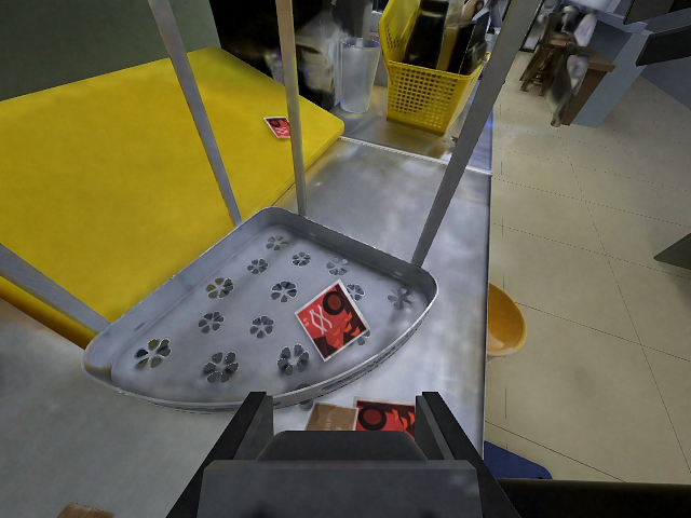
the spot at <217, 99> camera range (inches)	18.8
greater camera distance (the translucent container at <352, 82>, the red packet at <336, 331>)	translucent container
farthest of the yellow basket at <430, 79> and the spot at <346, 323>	yellow basket at <430, 79>
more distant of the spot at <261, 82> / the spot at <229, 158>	spot at <261, 82>
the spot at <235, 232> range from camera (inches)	11.4
